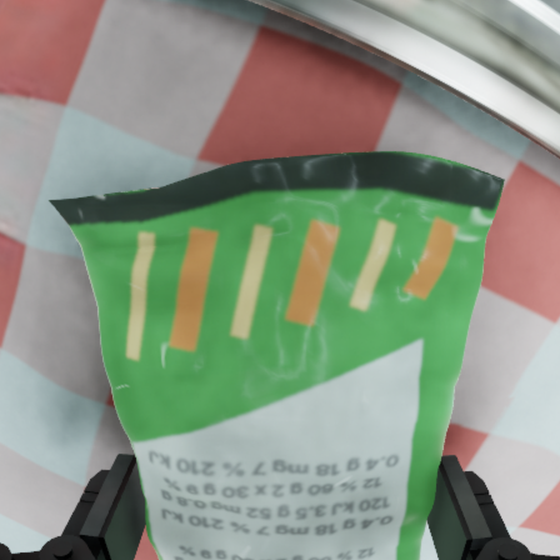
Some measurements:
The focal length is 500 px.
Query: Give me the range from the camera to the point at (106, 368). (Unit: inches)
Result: 4.4 inches.
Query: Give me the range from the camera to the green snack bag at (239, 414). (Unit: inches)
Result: 4.0 inches.
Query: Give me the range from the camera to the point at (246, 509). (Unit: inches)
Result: 4.3 inches.
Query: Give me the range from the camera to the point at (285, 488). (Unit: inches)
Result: 4.3 inches.
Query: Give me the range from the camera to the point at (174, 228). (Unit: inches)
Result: 4.0 inches.
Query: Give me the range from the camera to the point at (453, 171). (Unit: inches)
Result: 3.6 inches.
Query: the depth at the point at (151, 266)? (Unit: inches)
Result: 4.0 inches.
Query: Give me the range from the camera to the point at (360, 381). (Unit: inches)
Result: 4.2 inches.
